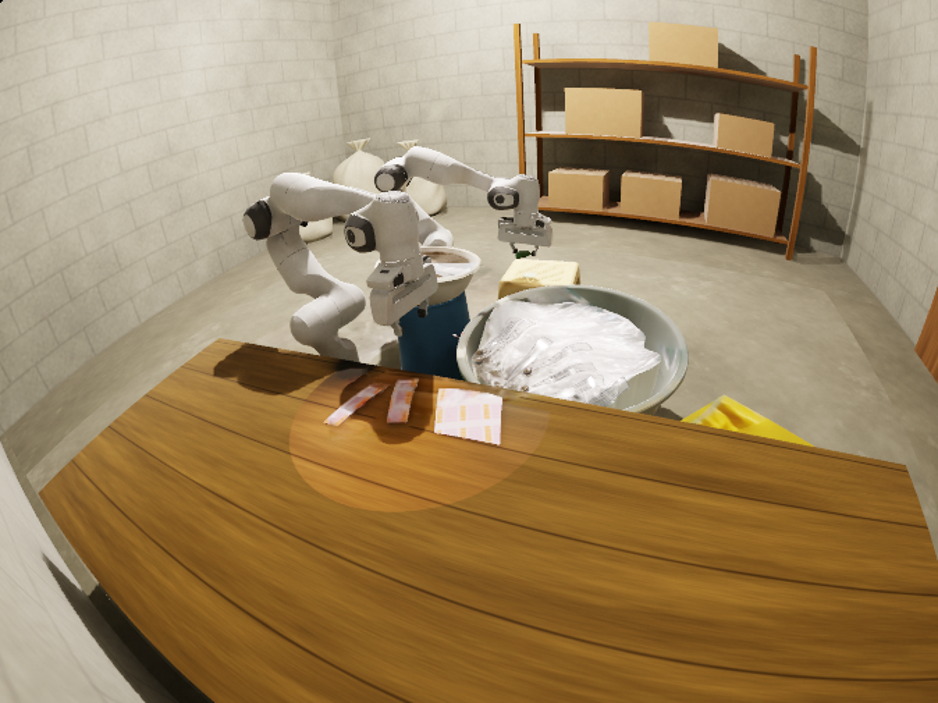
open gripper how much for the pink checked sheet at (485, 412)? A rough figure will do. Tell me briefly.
Probably around 12 cm.
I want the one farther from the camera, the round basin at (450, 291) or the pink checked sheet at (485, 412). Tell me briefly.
The round basin.
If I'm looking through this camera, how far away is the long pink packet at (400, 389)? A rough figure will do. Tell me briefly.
Estimated at 85 cm.
